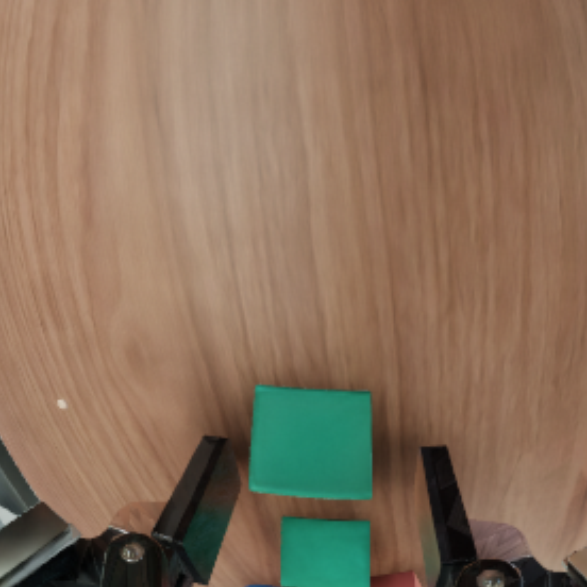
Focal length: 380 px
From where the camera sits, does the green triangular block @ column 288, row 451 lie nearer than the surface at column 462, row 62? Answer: nope
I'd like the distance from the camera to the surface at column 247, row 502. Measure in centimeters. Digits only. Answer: 12.1
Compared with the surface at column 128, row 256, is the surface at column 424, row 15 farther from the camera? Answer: nope
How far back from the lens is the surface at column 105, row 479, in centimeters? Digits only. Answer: 13.5
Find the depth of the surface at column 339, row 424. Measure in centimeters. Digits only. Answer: 9.1
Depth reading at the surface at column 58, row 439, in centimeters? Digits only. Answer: 13.3
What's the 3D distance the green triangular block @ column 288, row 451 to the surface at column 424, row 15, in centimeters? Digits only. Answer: 10.5
